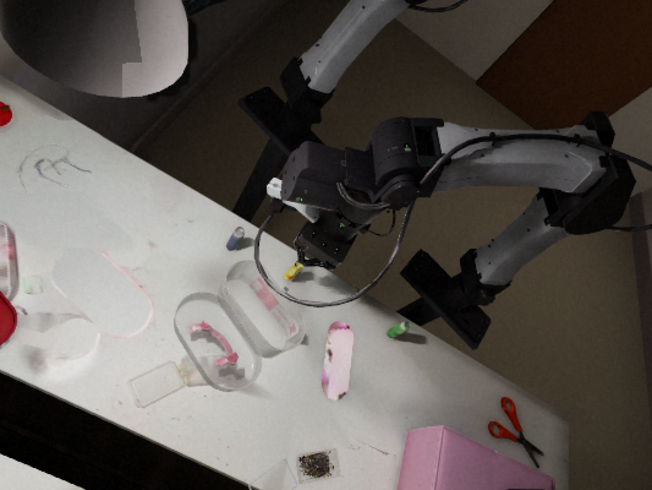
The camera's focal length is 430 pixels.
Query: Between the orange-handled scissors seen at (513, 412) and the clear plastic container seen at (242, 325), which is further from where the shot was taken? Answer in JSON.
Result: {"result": "orange-handled scissors"}
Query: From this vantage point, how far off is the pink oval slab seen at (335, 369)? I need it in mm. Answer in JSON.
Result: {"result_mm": 703}
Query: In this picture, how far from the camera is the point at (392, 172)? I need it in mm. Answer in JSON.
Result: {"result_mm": 429}
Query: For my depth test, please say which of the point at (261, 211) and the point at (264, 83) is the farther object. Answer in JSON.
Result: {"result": "point at (264, 83)"}
